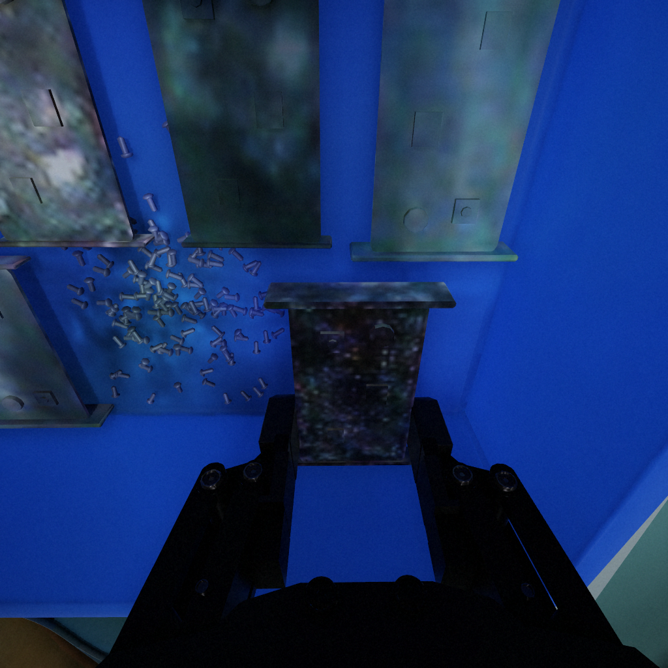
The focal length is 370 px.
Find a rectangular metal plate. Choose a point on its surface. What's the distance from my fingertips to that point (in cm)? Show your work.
Where the fingertips would meet: at (353, 414), depth ≈ 11.8 cm
Rectangular metal plate: at (425, 179), depth ≈ 9.1 cm
Forward = object depth - fingertip depth = 9.1 - 11.8 = -2.7 cm
Right of the fingertips ≈ 1.6 cm
Down from the fingertips ≈ -6.3 cm
Total distance = √(forward² + right² + down²) = √((-2.7)² + 1.6² + (-6.3)²) = 7.0 cm
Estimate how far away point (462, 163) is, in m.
0.090
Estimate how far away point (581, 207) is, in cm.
8.1
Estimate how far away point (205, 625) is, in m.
0.065
